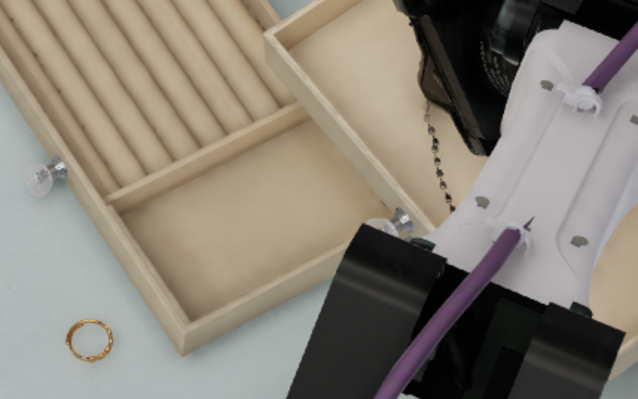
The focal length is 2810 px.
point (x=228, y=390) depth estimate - 1.33 m
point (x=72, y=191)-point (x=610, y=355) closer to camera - point (x=610, y=355)
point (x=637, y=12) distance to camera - 1.05 m
